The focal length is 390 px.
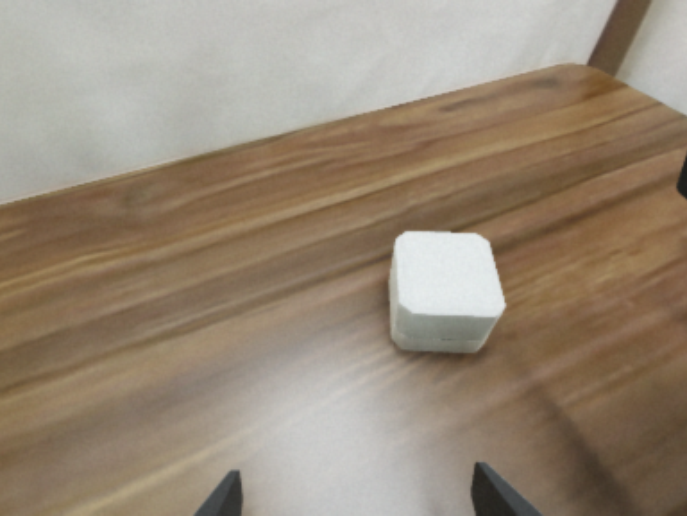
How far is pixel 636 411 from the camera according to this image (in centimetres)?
19.1

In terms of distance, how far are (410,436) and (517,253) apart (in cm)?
13.7

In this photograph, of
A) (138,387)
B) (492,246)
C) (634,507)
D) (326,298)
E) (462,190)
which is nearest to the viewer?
(634,507)

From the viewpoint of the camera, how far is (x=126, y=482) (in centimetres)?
16.9

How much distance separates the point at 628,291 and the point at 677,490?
0.11 metres

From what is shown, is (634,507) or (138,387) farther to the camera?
(138,387)

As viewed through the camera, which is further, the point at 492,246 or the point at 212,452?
the point at 492,246

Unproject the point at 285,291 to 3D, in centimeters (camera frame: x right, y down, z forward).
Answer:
(-3.5, 2.0, 23.4)

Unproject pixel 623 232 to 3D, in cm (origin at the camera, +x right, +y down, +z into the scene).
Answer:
(18.7, -1.7, 26.7)

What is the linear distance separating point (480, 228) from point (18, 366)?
11.10 inches

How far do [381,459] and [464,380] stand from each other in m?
0.06

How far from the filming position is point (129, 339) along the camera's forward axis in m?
0.21

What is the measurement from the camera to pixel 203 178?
0.30m

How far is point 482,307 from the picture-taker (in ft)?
0.59

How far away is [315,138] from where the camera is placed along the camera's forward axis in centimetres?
33.5

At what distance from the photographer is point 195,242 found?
0.848ft

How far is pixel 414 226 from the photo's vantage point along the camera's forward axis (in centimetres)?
26.9

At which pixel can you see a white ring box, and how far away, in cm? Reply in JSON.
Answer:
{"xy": [444, 289], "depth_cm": 18.5}
